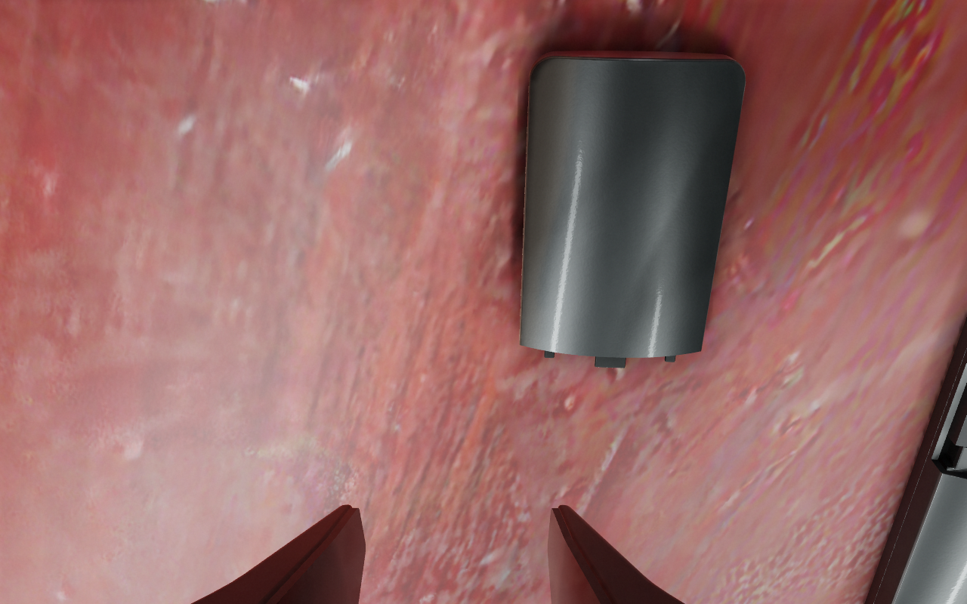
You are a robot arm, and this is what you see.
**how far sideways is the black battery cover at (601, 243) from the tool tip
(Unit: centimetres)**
2.6 cm right

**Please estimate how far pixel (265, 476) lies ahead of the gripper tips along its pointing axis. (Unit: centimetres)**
4.0 cm

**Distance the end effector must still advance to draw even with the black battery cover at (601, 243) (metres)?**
0.042 m

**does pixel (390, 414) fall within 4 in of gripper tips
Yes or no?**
Yes

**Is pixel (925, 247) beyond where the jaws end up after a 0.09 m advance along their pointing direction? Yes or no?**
No

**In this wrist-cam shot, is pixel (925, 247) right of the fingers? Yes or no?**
Yes

